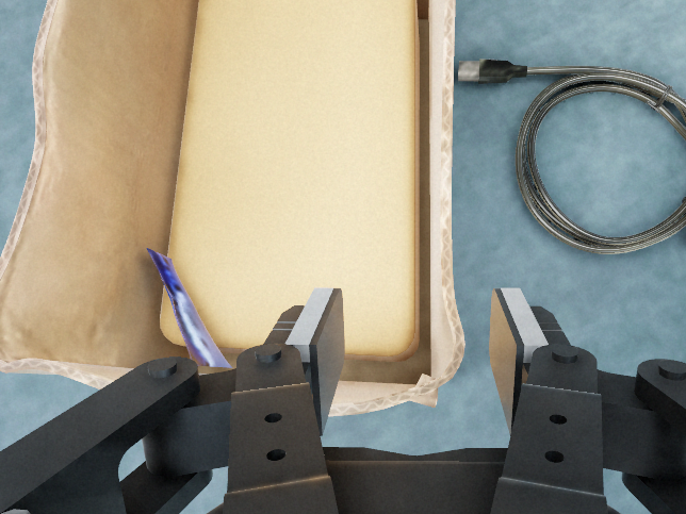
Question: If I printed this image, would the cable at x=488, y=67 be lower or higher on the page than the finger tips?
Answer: higher

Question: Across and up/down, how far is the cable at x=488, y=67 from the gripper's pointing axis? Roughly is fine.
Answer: right by 4cm / up by 6cm

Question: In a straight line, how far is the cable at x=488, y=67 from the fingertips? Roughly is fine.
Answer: 25cm

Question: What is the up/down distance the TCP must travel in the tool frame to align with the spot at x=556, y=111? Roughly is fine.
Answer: up by 4cm

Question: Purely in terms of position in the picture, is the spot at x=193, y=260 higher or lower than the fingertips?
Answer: higher

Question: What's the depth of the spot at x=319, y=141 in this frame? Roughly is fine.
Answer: 29cm

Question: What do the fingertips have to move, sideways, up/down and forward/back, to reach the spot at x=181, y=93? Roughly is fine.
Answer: left by 12cm / up by 5cm / forward by 18cm

